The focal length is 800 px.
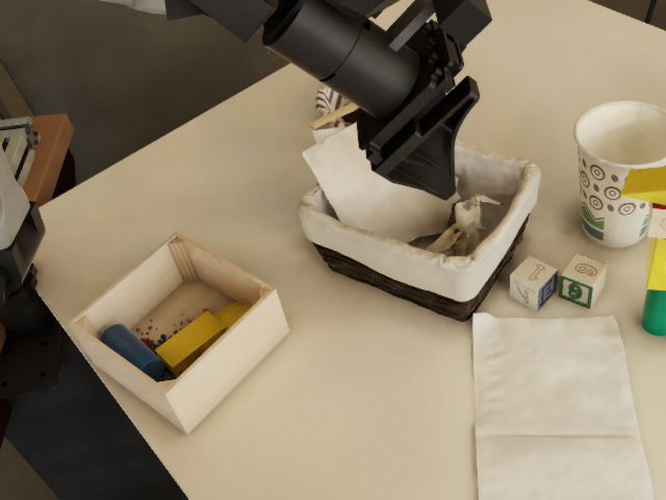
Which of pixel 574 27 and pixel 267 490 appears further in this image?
pixel 574 27

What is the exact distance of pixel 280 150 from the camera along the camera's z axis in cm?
92.1

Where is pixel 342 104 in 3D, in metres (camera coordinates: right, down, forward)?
(0.012, -0.172, 0.949)

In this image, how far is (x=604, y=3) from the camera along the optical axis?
7.741ft

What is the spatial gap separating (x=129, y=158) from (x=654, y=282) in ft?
1.99

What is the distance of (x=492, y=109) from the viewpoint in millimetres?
914

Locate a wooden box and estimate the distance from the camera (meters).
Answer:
(209, 281), 0.779 meters

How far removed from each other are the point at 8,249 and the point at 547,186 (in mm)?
530

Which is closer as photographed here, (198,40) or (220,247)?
(220,247)

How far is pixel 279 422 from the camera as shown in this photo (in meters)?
0.67

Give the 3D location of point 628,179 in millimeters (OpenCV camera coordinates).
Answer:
(218, -52, 591)

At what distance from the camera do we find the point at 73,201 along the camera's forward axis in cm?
91.4

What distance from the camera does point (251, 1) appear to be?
51.8 cm

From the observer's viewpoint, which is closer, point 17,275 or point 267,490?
point 267,490

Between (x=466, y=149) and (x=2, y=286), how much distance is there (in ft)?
1.51

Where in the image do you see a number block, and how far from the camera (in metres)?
(583, 289), 0.694 metres

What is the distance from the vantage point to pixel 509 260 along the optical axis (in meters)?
0.75

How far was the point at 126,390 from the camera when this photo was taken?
2.362ft

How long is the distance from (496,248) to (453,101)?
147mm
